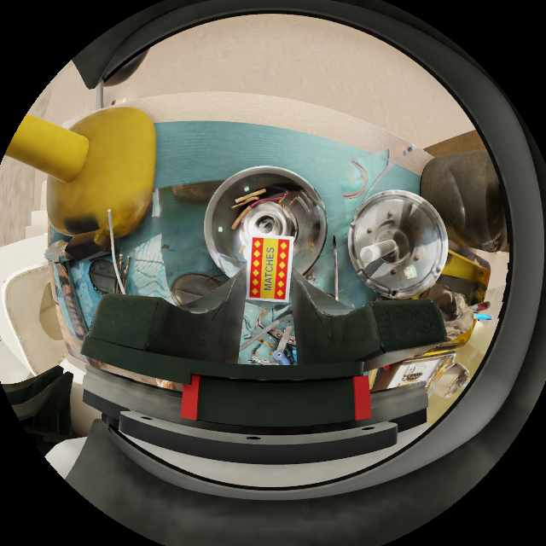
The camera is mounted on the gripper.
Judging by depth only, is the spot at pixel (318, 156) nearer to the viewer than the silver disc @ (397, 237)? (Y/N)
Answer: N
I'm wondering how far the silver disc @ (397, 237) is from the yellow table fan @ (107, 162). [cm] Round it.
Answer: That's roughly 34 centimetres.
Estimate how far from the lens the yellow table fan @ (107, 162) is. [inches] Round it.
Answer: About 6 inches.
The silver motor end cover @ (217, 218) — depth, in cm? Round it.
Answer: 23 centimetres, roughly.
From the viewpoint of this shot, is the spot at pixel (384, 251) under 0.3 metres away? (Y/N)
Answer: Y
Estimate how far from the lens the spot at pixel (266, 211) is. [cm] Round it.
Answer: It's about 22 centimetres away.
